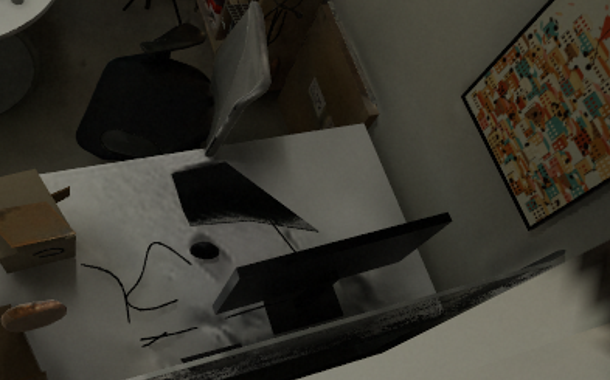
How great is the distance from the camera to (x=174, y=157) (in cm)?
216.7

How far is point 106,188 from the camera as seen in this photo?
2034mm

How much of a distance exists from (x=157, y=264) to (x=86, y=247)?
0.23m

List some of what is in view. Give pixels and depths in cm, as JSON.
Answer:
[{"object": "office chair", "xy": [143, 123], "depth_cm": 244.4}]

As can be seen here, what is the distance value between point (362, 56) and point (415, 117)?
418mm

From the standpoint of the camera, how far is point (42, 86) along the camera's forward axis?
2.94 m

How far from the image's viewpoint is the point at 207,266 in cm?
202.4

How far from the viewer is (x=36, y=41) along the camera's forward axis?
3.04 meters

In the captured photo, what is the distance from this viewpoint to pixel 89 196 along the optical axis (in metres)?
2.00

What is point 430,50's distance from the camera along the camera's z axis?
218.7cm

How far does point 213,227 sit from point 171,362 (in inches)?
18.88

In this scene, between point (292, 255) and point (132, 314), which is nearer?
point (292, 255)

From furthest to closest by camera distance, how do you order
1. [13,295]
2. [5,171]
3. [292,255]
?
[5,171] > [13,295] > [292,255]

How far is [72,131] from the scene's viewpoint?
2.88 m

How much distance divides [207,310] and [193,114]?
3.085 ft

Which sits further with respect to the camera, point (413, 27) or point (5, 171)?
point (5, 171)

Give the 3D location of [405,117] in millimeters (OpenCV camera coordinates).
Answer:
(381, -277, 2386)

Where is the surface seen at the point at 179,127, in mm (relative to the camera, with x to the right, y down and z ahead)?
(-517, -254, 2489)
